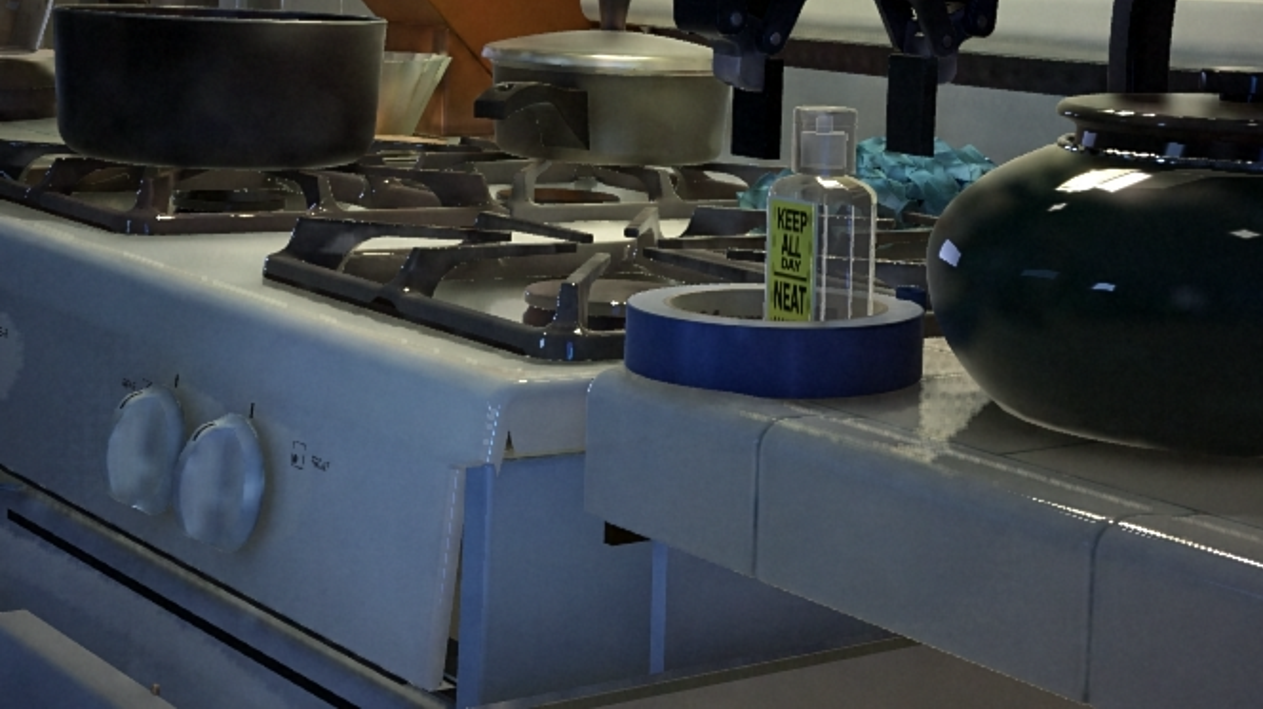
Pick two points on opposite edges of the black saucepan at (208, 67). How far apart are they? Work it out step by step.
True span ≈ 18.0 cm
Opposite edges: (53, 48), (380, 89)
Apparent span = √((380 − 53)² + (89 − 48)²) = 330 px
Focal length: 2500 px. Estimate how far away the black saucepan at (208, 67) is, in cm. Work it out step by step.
Distance = focal length × true span / apparent span = 2500 × 18.0 / 330 = 136.4 cm
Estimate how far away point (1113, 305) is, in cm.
78.0
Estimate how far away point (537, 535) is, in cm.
90.4
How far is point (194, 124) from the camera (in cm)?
134.3
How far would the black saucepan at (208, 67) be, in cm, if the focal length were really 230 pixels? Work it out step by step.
Distance = focal length × true span / apparent span = 230 × 18.0 / 330 = 12.5 cm
